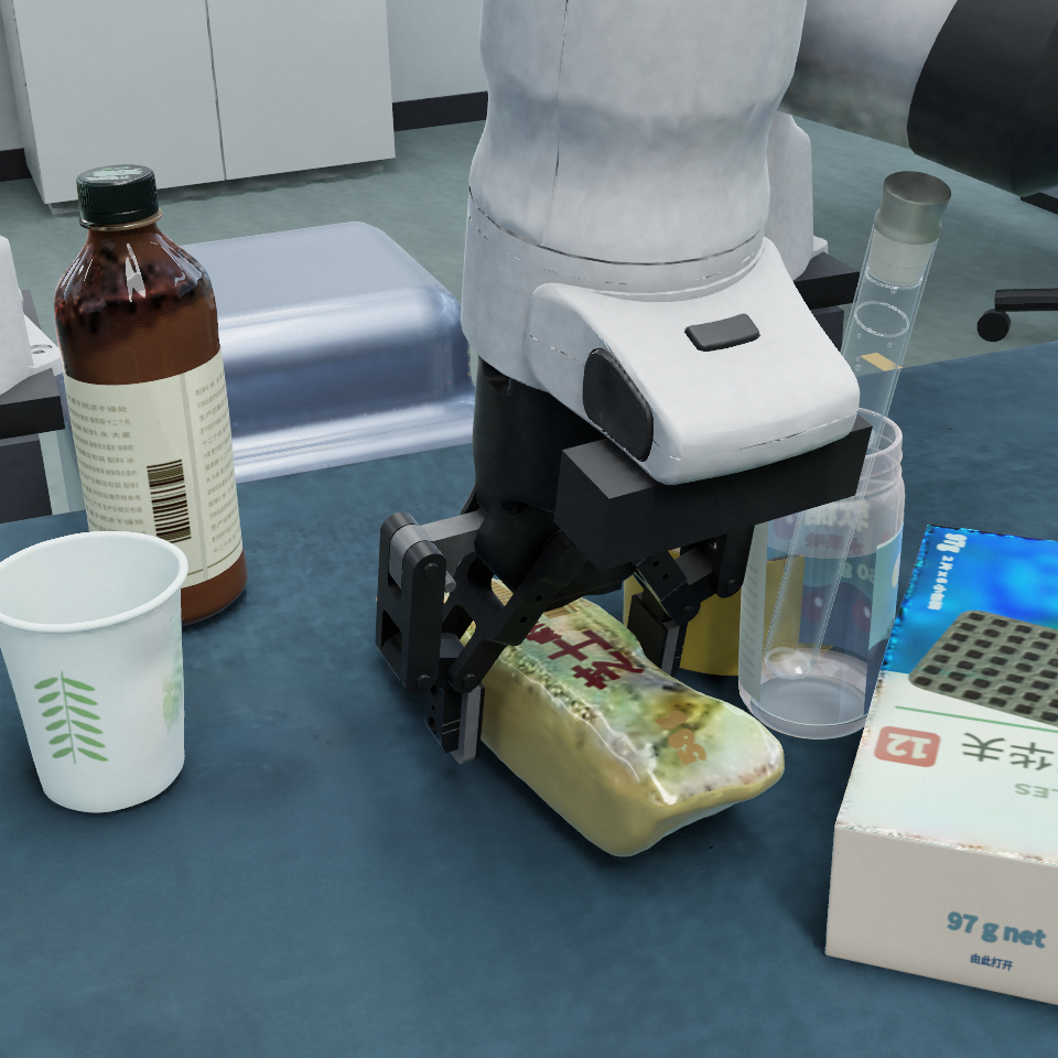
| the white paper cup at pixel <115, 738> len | 10.1 centimetres |
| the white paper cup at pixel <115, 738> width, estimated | 6.1 centimetres |
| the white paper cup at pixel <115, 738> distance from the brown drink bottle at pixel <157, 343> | 16.2 centimetres |
